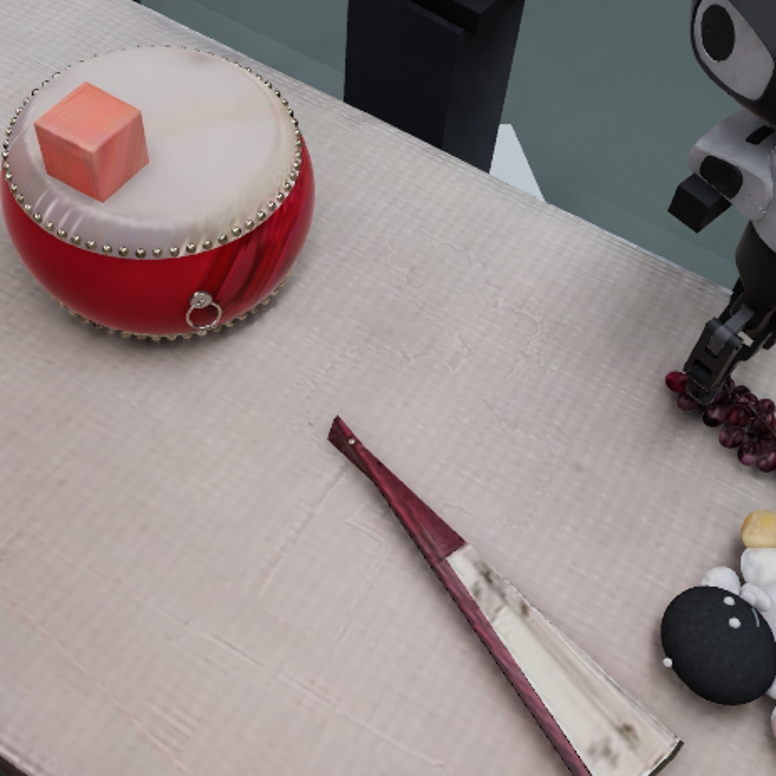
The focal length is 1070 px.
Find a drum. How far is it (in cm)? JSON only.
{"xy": [223, 139], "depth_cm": 79.1}
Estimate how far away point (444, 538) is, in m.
0.757
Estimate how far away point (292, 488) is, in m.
0.781
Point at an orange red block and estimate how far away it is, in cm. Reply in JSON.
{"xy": [96, 148], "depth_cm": 70.7}
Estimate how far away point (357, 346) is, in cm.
85.8
